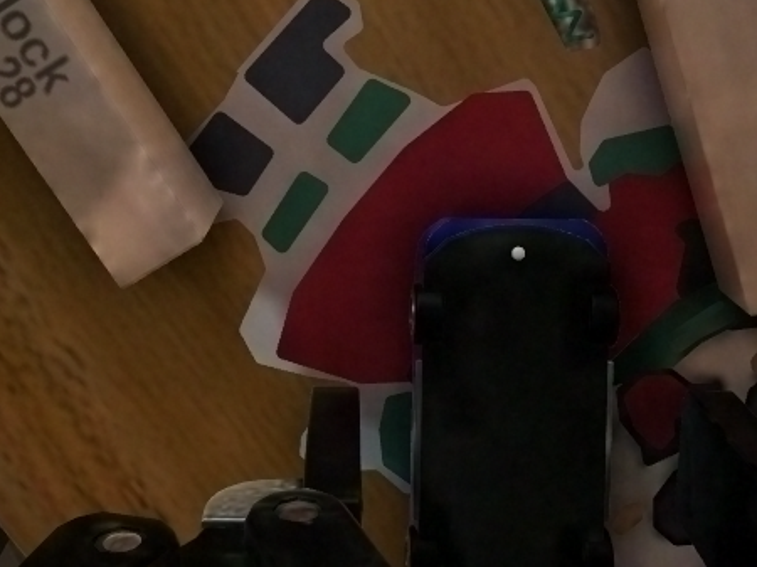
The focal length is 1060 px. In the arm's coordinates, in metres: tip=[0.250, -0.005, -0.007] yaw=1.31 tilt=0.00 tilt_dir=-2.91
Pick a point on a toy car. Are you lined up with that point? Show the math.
Toy car: at (534, 291)
Where the gripper would land: (511, 429)
Offset right in the picture ≈ 0.003 m
Offset up in the picture ≈ 0.021 m
Picture right, in the arm's axes = (cos(yaw), sin(yaw)) = (cos(1.31), sin(1.31)) = (0.258, 0.966)
Picture up, in the arm's axes = (-sin(yaw), cos(yaw)) = (-0.966, 0.258)
Move = offset right * picture right + offset up * picture up = 0.003 * (0.258, 0.966) + 0.021 * (-0.966, 0.258) = (-0.020, 0.008) m
Target = tip + move = (0.250, -0.005) + (-0.020, 0.008) = (0.230, 0.003) m
Length of the move = sqrt((-0.020)^2 + 0.008^2) = 0.022 m
Lined up (within 0.02 m)? 0.022 >= 0.02, so no
